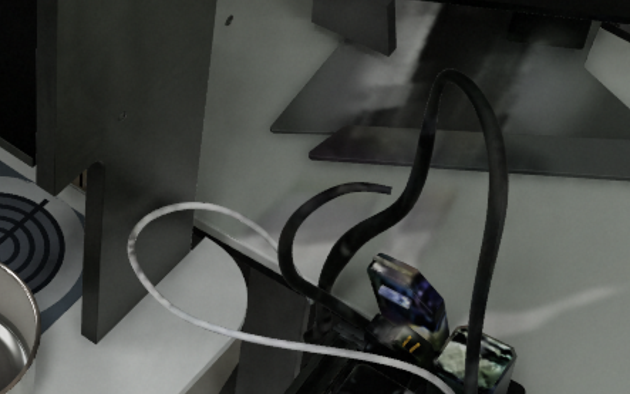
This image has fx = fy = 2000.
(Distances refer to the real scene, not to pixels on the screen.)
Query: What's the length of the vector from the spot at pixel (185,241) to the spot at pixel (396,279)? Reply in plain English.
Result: About 0.14 meters.
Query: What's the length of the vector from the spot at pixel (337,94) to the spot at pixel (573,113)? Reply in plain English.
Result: About 0.17 meters.
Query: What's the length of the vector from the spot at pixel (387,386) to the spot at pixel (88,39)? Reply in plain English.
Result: About 0.32 meters.
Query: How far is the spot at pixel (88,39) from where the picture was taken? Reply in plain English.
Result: I'd say 1.00 meters.
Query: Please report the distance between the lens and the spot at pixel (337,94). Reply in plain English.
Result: The camera is 1.44 meters from the spot at pixel (337,94).
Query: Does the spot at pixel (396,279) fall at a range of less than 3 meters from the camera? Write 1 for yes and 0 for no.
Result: 1
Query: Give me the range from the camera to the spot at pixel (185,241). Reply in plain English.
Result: 1.27 meters or so.
